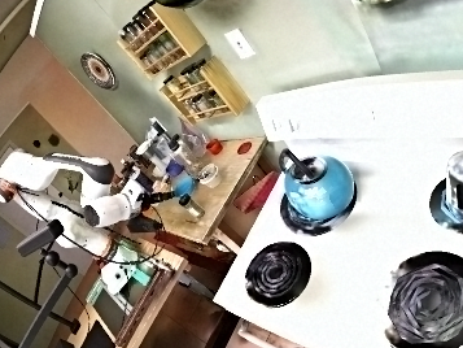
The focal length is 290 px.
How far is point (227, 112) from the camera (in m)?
1.114
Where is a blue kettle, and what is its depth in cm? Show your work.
Pixel: (320, 186)
Opposite edges: (284, 181), (353, 192)
Apparent span = sqrt((353 - 284)**2 + (192 - 181)**2) = 70 px
Actual span ~ 19.6 cm
Distance = focal length * actual span / apparent span = 290 * 19.6 / 70 = 81.2 cm
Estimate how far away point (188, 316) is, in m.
2.077
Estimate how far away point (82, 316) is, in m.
1.284
